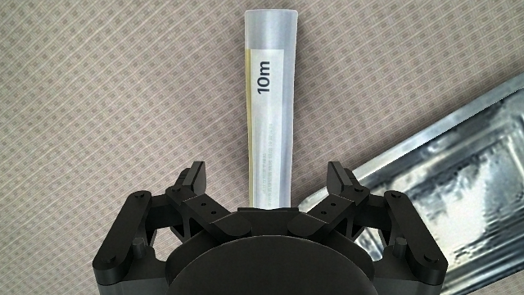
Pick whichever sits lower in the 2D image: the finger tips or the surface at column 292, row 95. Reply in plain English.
In the 2D image, the finger tips appear lower than the surface at column 292, row 95.

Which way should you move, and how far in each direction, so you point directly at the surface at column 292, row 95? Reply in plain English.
Lining the jaws up with the surface at column 292, row 95 requires a translation of 20 mm to the right and 47 mm up.

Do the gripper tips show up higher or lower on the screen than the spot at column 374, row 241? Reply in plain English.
In the picture, the gripper tips appear higher than the spot at column 374, row 241.

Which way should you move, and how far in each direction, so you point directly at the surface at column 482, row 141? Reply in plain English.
Lining the jaws up with the surface at column 482, row 141 requires a translation of 189 mm to the right and 3 mm up.

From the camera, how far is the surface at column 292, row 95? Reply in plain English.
In this image, the depth of the surface at column 292, row 95 is roughly 230 mm.

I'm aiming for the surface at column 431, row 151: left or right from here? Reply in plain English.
Relative to my fingers, the surface at column 431, row 151 is on my right.

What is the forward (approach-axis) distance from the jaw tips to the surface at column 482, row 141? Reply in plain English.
The axial distance from the jaws to the surface at column 482, row 141 is 50 mm.

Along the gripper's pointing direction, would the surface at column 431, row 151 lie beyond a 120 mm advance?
no

